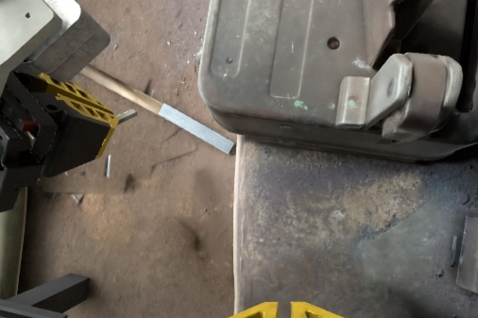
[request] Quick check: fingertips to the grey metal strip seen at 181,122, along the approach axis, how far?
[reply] 38.7 centimeters in the pointing direction.
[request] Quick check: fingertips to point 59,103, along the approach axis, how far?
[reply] 10.0 centimeters in the pointing direction.
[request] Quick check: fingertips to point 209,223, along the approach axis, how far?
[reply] 33.6 centimeters in the pointing direction.
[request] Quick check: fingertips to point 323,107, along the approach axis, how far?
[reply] 16.3 centimeters in the pointing direction.
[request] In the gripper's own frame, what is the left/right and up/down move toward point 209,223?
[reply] The in-plane displacement from the gripper axis to point 209,223 amounts to 12.6 centimeters to the left and 14.5 centimeters down.
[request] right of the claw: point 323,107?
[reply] Yes.
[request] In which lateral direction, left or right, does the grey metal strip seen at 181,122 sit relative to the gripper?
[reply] From what I can see, left.
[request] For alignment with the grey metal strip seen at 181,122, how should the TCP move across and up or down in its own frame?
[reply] It's 17.8 centimeters to the left and 2.8 centimeters up.
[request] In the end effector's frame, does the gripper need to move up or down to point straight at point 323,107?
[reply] To aim directly at point 323,107, the end effector must shift, in its own frame, up.
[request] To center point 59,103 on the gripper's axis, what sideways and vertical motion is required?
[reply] The in-plane displacement from the gripper axis to point 59,103 amounts to 15.0 centimeters to the left and 6.8 centimeters up.
